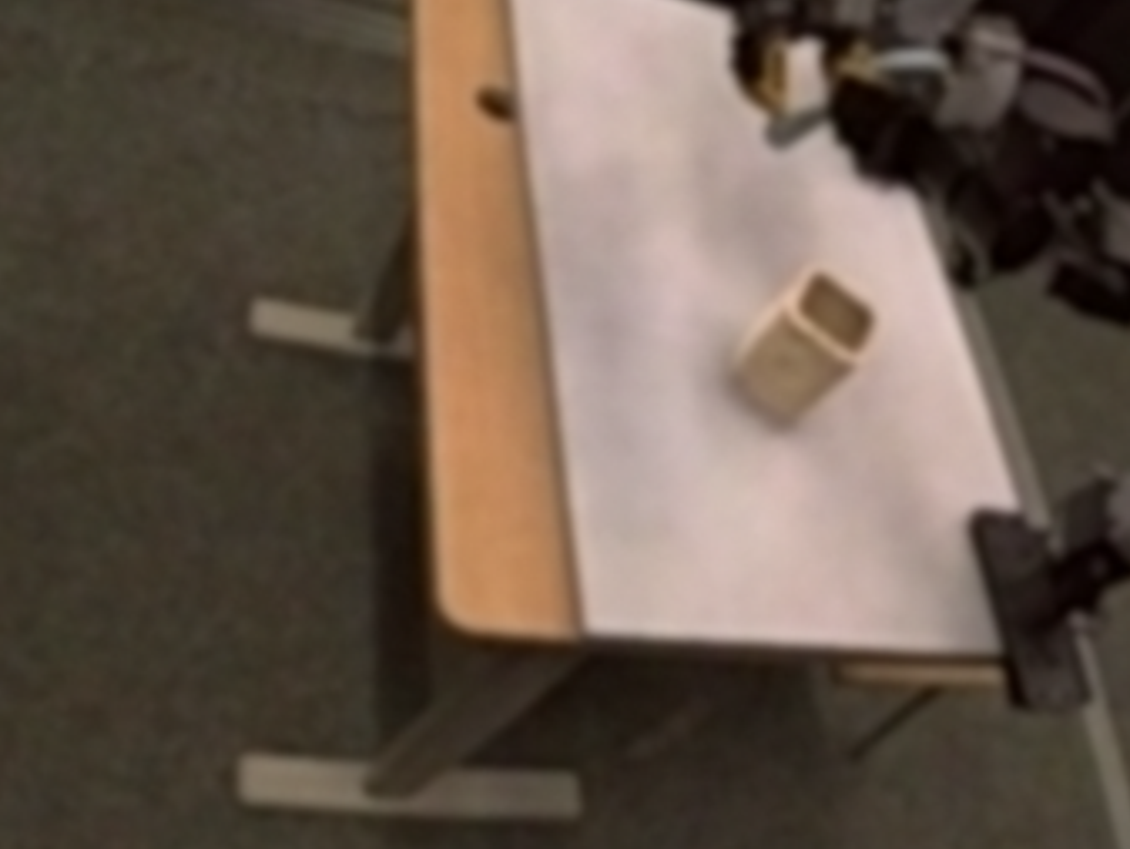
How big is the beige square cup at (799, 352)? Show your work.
Actual size ≈ 12.8 cm
Opposite edges: (755, 402), (855, 292)
Apparent size = sqrt((855 - 755)^2 + (402 - 292)^2) = 149 px
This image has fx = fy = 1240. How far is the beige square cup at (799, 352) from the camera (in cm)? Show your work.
Distance from the camera = focal length * actual size / apparent size = 1240 * 12.8 / 149 = 106.5 cm
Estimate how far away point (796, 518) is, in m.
1.015
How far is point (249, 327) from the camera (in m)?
1.698
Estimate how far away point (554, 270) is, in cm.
106.0
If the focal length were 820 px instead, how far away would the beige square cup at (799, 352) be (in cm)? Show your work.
Distance from the camera = focal length * actual size / apparent size = 820 * 12.8 / 149 = 70.4 cm
